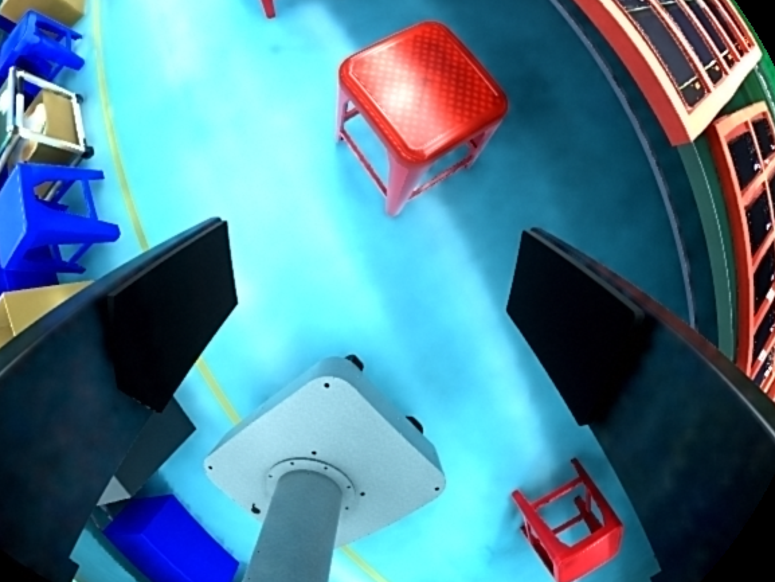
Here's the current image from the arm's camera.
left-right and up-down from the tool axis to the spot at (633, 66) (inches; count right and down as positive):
(9.4, -5.6)
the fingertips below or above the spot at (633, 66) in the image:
below
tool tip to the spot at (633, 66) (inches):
12.4
